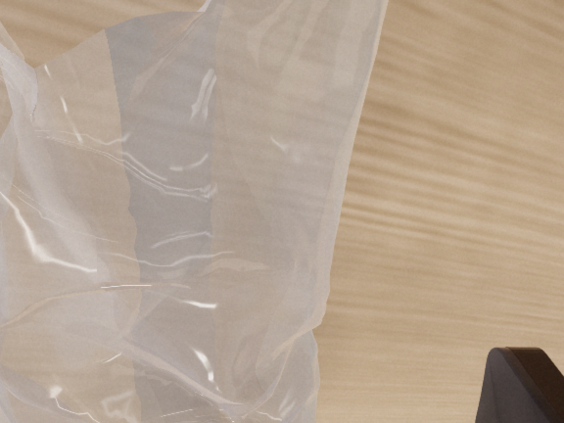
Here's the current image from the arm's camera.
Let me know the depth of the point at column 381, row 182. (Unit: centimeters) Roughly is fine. 17 centimeters
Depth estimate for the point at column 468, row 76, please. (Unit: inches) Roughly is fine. 6 inches
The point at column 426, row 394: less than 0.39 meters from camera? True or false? True
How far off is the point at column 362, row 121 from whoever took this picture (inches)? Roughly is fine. 6 inches
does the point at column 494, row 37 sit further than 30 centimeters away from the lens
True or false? False
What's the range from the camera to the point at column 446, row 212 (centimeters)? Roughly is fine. 18 centimeters
